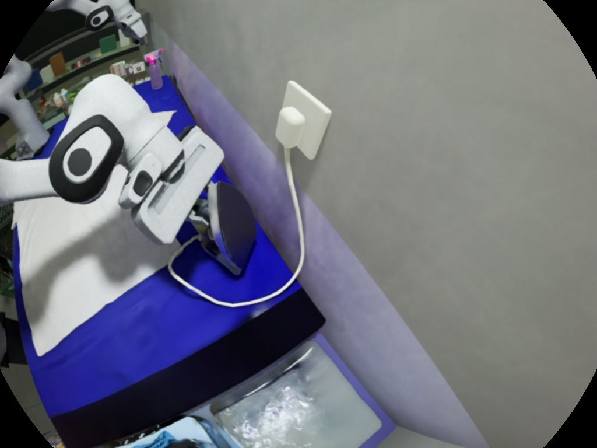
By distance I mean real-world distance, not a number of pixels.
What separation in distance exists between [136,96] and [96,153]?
0.324ft

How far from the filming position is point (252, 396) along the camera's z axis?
41.2 cm

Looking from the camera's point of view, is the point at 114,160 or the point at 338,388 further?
the point at 338,388

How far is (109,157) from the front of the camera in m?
0.198

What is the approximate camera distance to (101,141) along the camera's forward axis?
18.4 centimetres

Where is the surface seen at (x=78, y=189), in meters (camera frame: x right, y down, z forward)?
(-0.252, -0.040, 0.174)

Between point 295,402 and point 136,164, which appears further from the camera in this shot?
point 295,402

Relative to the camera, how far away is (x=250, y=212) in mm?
437

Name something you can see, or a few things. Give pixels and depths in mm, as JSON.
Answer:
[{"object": "iron cord", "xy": [294, 197], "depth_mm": 355}, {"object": "grey iron", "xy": [223, 241], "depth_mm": 351}]

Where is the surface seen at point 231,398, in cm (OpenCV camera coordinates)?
(-15.2, 39.9, 40.1)

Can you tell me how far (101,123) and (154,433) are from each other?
0.535m

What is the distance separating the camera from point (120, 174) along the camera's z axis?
0.531 metres

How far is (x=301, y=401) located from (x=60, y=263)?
0.716 meters

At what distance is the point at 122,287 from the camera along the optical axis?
1.312ft

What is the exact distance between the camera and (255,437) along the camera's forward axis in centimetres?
35.8

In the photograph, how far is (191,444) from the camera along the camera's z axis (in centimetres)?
23.1

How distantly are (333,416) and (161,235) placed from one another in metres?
0.547

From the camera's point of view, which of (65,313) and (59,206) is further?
(59,206)
